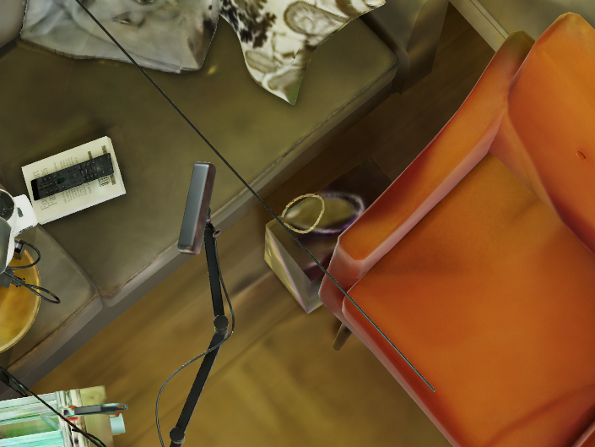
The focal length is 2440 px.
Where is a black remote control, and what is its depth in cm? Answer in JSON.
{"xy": [48, 182], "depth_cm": 511.2}
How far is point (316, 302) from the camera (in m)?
5.524
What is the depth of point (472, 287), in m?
5.131
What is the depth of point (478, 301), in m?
5.126
